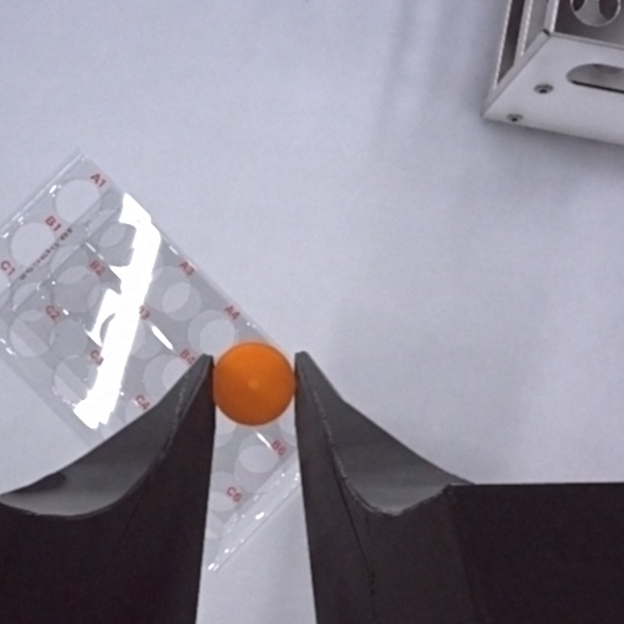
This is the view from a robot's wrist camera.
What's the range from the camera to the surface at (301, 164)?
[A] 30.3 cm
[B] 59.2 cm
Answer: [A] 30.3 cm
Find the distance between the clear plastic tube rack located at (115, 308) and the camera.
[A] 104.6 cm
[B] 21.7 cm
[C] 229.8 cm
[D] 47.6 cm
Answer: [B] 21.7 cm
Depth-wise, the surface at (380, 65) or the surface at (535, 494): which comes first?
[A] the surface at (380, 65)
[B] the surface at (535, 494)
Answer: [B] the surface at (535, 494)
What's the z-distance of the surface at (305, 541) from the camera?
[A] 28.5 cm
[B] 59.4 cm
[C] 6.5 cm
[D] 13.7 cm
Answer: [A] 28.5 cm
